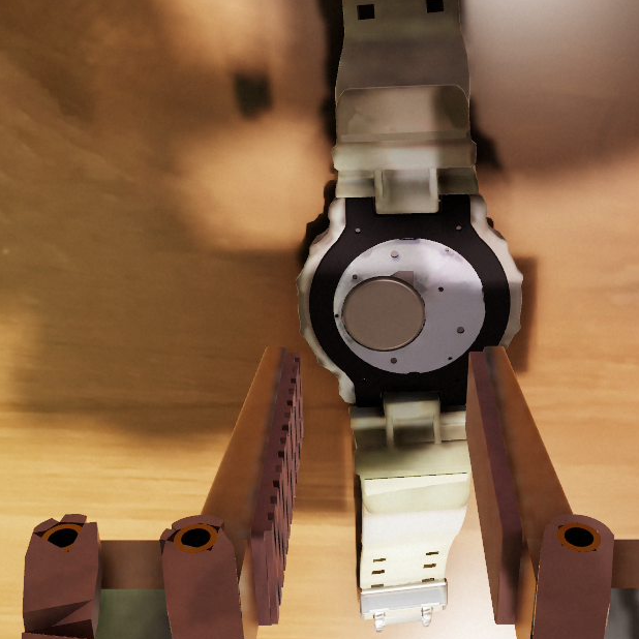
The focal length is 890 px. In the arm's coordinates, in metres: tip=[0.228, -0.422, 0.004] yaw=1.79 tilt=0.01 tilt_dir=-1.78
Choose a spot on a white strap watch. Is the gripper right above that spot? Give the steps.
White strap watch: pixel (405, 81)
Spot straight below the gripper: (385, 332)
Error right in the picture ≈ 0.004 m
Error up in the picture ≈ 0.059 m
Picture right, in the arm's axes = (cos(yaw), sin(yaw)) = (cos(1.79), sin(1.79)) = (-0.217, 0.976)
Picture up, in the arm's axes = (-sin(yaw), cos(yaw)) = (-0.976, -0.217)
Move = error right × picture right + error up × picture up = 0.004 × (-0.217, 0.976) + 0.059 × (-0.976, -0.217) = (-0.058, -0.009) m
Target = tip + move = (0.228, -0.422) + (-0.058, -0.009) = (0.170, -0.431) m
Length of the move = √((-0.058)² + (-0.009)²) = 0.059 m
Lined up (within 0.02 m)? 0.059 ≥ 0.02, so no
